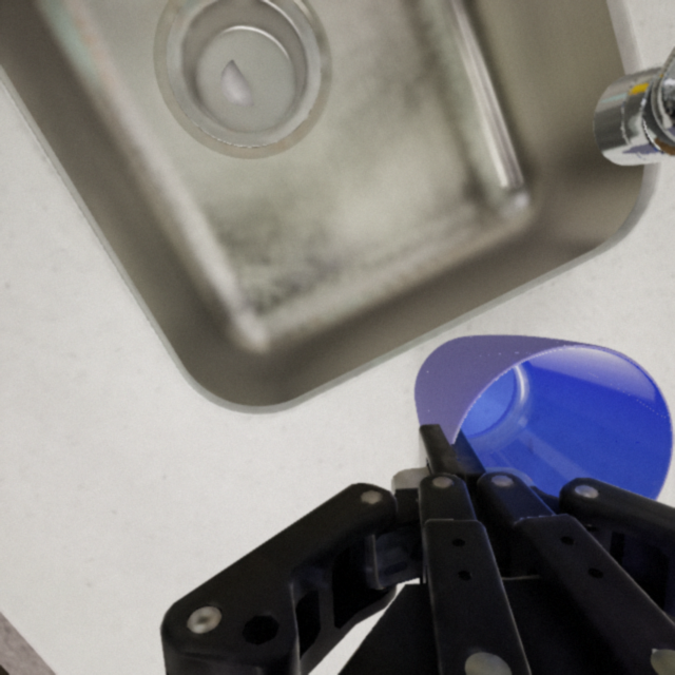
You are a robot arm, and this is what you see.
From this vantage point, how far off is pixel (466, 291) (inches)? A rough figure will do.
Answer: Pixel (466, 291) sits about 13 in away.
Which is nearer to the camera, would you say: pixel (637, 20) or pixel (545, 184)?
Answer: Pixel (637, 20), I think.
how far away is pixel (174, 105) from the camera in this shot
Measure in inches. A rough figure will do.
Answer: Pixel (174, 105) sits about 14 in away.
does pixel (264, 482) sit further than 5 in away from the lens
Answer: yes
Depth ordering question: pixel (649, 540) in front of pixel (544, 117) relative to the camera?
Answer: yes
